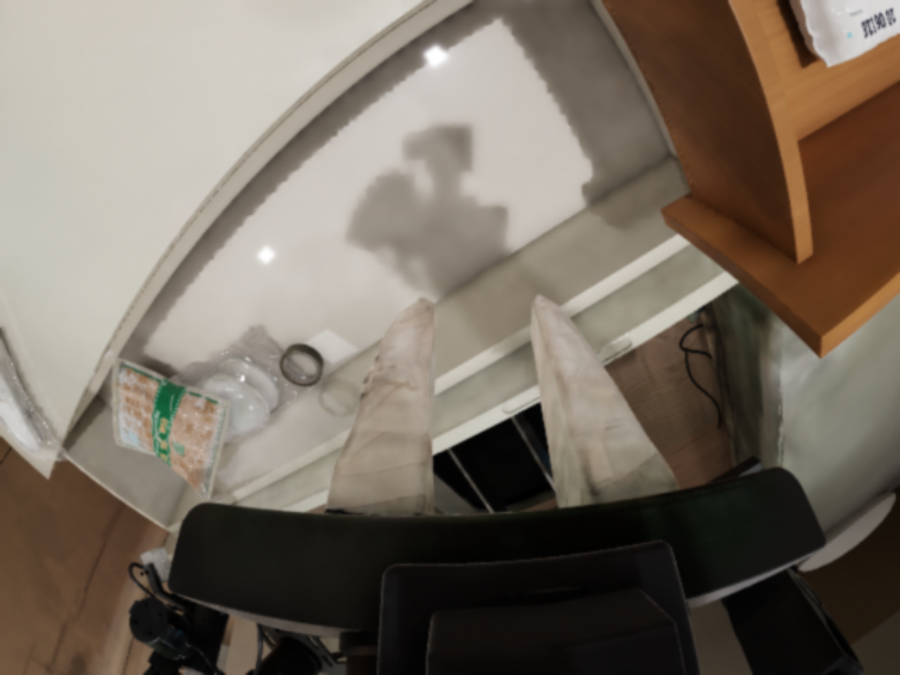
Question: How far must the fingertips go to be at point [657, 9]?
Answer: approx 16 cm

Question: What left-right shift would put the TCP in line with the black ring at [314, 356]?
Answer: 19 cm left, approximately.

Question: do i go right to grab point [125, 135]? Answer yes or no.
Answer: no

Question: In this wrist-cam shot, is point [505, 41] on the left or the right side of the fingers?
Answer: I'd say right.

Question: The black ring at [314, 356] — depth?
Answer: It's about 52 cm away.

